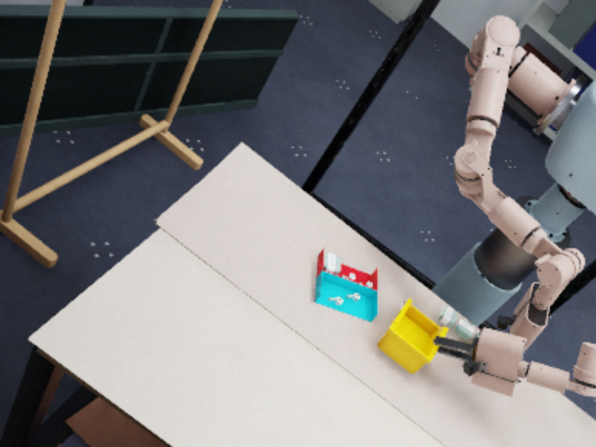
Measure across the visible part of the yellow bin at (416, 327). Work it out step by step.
True span ≈ 12.0 cm
Edges: (391, 321), (434, 355)
Span in pixels = √((434 - 391)² + (355 - 321)²) = 55 px
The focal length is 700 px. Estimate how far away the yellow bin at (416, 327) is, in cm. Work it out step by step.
Depth = focal length · true span / span in pixels = 700 · 12.0 / 55 = 152.7 cm
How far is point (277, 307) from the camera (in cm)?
147.6
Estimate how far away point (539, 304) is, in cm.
158.8
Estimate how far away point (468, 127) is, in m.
1.525
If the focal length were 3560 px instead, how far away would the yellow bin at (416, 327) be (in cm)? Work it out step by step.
Depth = focal length · true span / span in pixels = 3560 · 12.0 / 55 = 776.7 cm
